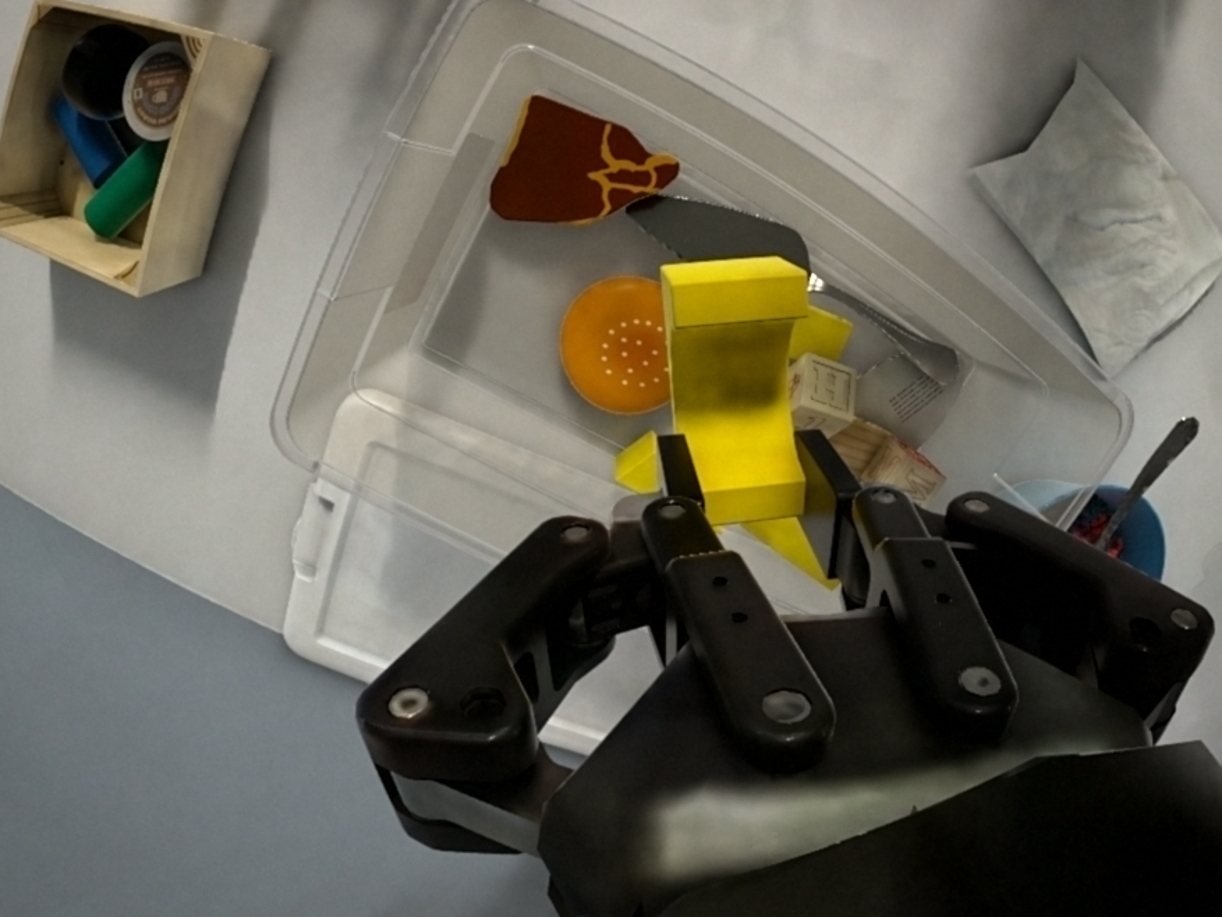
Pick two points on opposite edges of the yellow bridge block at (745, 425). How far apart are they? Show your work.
Real size ≈ 6.2 cm
Opposite edges: (732, 259), (754, 521)
Apparent size = √((754 − 732)² + (521 − 259)²) = 263 px
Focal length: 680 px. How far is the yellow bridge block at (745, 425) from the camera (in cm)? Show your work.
Distance = focal length × real size / apparent size = 680 × 6.2 / 263 = 16.0 cm
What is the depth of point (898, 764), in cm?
7.0
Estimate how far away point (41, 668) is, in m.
0.294
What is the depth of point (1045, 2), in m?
0.267
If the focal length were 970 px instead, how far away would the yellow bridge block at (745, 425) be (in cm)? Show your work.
Distance = focal length × real size / apparent size = 970 × 6.2 / 263 = 22.9 cm
